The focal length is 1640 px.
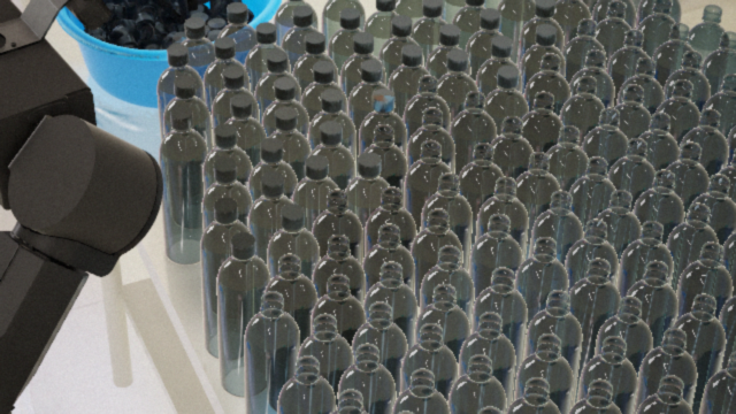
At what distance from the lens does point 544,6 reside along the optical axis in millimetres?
2223

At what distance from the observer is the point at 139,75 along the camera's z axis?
2.346 meters

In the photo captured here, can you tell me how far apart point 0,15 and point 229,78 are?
0.376 meters

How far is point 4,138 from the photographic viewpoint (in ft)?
5.445

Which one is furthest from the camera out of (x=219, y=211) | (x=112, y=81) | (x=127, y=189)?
(x=112, y=81)

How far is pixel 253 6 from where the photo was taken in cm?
251.8

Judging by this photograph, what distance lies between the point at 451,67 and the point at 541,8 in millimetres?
184

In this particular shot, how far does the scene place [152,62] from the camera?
2322 millimetres

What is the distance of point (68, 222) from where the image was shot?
5.249 feet

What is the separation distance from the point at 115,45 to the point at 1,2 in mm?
503

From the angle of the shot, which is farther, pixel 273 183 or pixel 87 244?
pixel 273 183

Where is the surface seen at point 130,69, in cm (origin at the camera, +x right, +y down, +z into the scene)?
(-33.9, -19.6, 234.2)

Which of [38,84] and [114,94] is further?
[114,94]

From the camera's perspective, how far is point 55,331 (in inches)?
65.38

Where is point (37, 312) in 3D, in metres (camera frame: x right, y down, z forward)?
(-0.328, 0.104, 1.627)

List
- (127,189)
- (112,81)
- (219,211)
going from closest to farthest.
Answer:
(127,189), (219,211), (112,81)

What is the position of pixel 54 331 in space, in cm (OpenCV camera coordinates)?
(-31.6, 12.6, 165.4)

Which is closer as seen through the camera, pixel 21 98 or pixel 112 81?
pixel 21 98

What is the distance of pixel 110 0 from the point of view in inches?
97.92

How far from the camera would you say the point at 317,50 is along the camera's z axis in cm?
215.7

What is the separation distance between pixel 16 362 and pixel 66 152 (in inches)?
8.48

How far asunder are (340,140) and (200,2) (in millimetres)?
636

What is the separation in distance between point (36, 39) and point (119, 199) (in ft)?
0.784
